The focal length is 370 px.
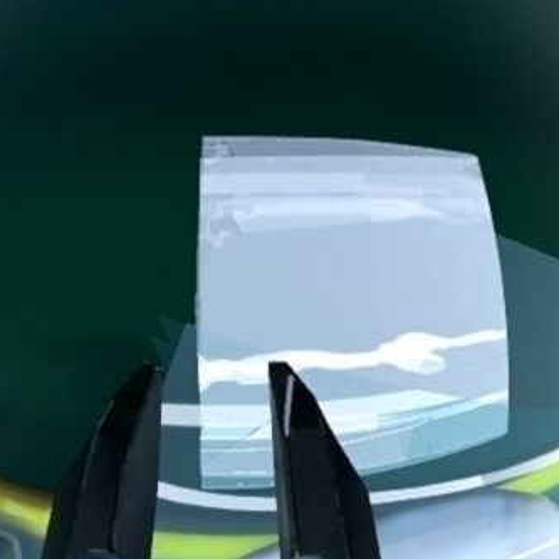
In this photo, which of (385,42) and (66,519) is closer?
(66,519)

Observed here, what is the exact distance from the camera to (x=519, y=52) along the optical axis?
16.9 cm

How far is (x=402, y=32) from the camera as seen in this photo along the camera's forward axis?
158mm

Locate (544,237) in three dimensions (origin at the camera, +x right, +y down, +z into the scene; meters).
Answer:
(0.129, -0.014, 0.148)

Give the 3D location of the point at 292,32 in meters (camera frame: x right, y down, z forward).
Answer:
(0.009, -0.117, 0.149)

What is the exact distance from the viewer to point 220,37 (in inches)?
5.69

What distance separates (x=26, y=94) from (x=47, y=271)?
0.090m

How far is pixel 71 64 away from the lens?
134 mm

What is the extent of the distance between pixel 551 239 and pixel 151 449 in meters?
0.185

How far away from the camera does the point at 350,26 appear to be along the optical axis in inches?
6.07

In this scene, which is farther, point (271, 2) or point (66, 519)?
point (271, 2)

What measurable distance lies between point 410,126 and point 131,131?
0.120 metres

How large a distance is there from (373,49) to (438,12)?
0.067 metres

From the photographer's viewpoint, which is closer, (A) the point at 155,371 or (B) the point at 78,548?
(B) the point at 78,548

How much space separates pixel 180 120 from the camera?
136 millimetres

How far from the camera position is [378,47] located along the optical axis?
154mm

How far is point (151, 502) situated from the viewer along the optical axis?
0.073 metres

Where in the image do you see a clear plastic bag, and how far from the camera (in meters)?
(449, 187), 0.138 meters
